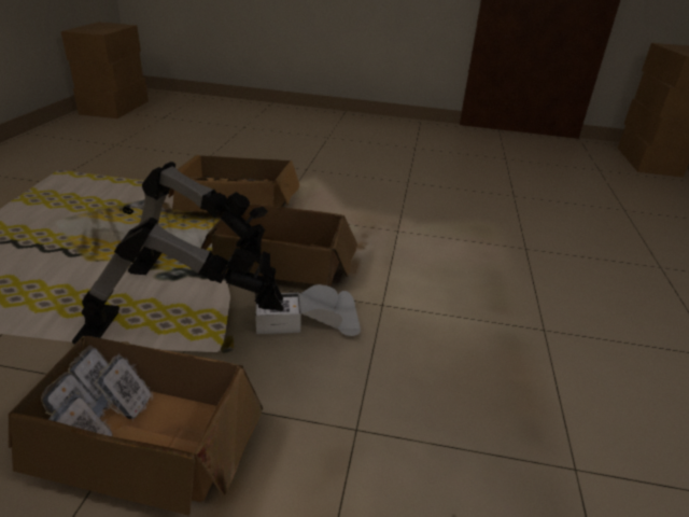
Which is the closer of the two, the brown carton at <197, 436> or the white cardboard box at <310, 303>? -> Pretty sure it's the brown carton.
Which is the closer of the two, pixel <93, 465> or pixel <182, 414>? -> Pretty sure it's pixel <93, 465>.
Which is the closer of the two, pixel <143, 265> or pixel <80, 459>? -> Pretty sure it's pixel <80, 459>.
